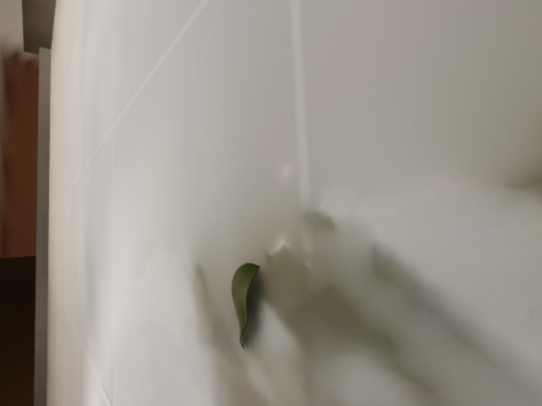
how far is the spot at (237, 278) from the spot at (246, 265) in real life 1.0 centimeters.
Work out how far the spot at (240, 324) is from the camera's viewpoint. 15.1 centimeters.
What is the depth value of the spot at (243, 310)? 14.8 centimeters.
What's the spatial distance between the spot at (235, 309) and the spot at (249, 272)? 2.5 centimeters.
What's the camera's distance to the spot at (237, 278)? 16.1 centimeters.
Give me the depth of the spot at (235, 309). 16.3 centimeters.
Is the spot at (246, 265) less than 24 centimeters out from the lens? Yes.
